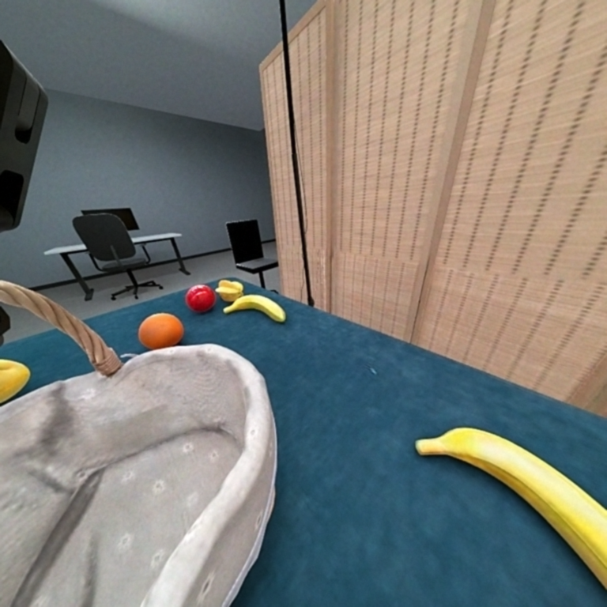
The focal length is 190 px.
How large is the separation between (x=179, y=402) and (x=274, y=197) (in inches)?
53.53

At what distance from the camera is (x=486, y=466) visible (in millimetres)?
184

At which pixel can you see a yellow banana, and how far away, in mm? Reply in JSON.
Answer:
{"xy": [497, 454], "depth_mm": 180}

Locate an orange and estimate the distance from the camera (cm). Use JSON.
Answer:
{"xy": [164, 326], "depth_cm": 39.2}

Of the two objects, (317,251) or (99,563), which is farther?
(317,251)

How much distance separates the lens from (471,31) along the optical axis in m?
0.520

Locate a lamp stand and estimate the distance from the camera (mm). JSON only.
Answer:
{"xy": [309, 295], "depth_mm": 925}

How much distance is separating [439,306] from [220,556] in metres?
0.939

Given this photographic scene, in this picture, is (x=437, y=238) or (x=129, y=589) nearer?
(x=129, y=589)

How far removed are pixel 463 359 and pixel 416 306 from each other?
0.898 feet

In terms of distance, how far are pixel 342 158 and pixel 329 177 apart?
94 mm

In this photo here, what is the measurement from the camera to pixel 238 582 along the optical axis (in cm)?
9.8

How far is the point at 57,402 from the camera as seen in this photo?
6.22 inches

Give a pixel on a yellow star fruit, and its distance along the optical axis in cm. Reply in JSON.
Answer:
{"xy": [231, 293], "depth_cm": 59.3}

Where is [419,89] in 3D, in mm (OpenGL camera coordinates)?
(387, 715, -636)

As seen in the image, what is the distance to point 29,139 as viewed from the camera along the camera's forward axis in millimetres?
70

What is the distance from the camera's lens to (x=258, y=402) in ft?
0.456

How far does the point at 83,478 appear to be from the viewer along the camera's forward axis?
0.169 m

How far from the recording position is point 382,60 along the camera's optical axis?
0.683 m

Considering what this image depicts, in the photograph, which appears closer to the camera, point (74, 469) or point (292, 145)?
point (74, 469)

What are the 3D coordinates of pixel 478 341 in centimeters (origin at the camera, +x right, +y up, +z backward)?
(66.4, -14.2, -72.1)
